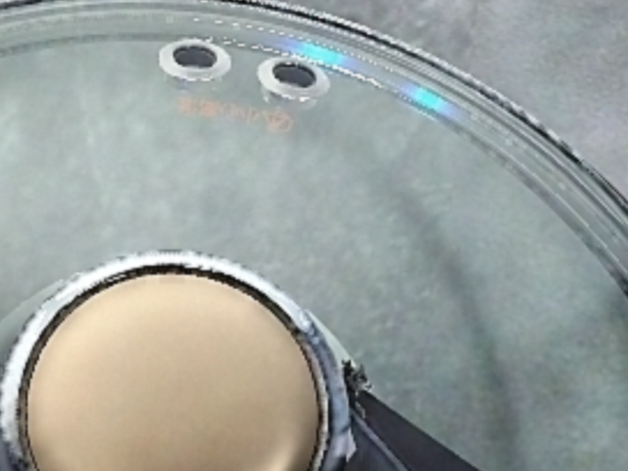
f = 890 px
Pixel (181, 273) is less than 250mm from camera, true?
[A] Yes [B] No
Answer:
[A]
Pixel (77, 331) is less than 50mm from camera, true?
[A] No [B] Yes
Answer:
[A]
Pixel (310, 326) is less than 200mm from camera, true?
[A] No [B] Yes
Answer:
[B]
